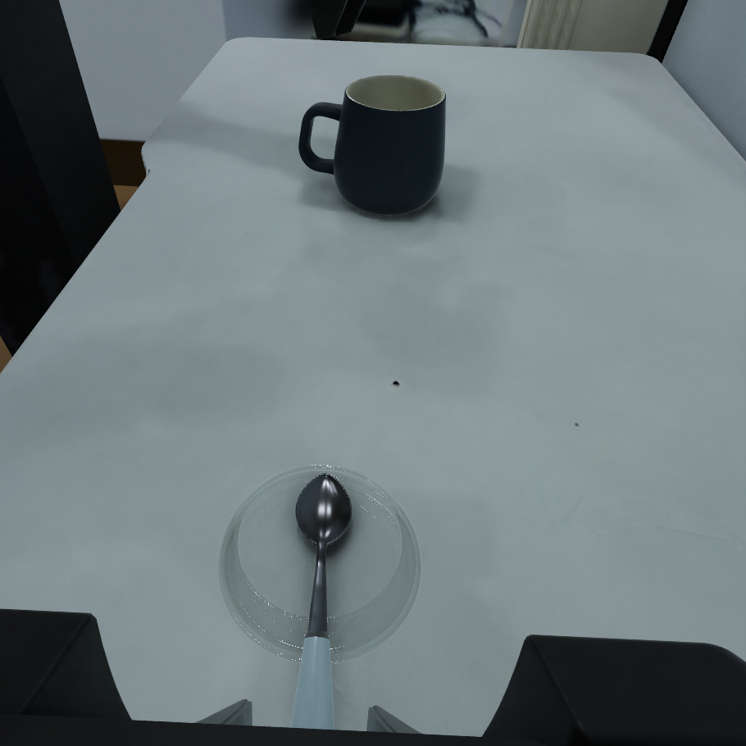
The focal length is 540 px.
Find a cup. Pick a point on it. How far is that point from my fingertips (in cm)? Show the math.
Where the fingertips would meet: pixel (309, 717), depth ≈ 14.5 cm
Cup: pixel (391, 141), depth ≈ 41.6 cm
Ahead = object depth - fingertip depth = 41.6 - 14.5 = 27.1 cm
Right of the fingertips ≈ 5.5 cm
Down from the fingertips ≈ -28.5 cm
Straight-line distance = √(ahead² + right² + down²) = √(27.1² + 5.5² + (-28.5)²) = 39.7 cm
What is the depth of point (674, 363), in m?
0.35
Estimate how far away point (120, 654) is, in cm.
22.6
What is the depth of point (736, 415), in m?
0.32
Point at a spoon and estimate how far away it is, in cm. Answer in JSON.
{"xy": [320, 524], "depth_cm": 26.3}
